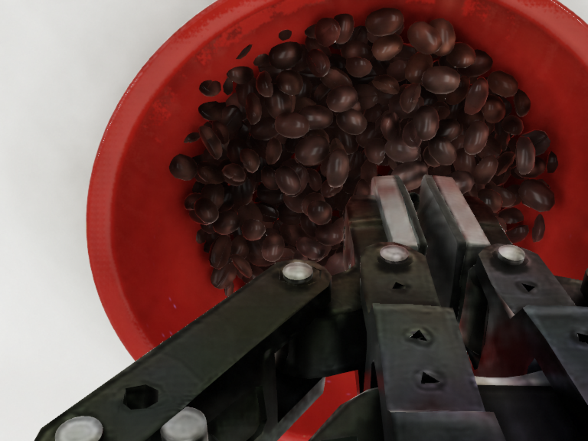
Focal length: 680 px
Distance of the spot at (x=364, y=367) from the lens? 126 mm
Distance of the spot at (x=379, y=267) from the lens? 123 mm
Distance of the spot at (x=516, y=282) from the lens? 120 mm
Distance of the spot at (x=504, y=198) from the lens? 227 mm
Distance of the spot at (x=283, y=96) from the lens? 212 mm
